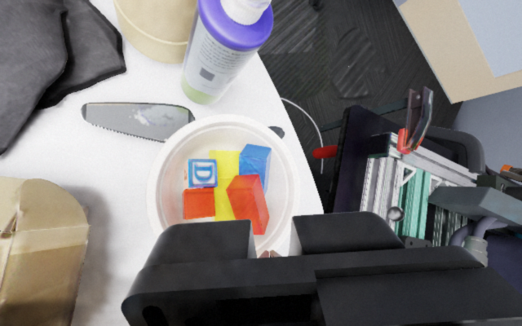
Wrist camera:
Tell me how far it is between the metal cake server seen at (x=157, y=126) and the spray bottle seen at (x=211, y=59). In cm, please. Around 11.3 cm, point to point.
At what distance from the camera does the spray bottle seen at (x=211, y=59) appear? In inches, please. About 6.5 in from the camera.
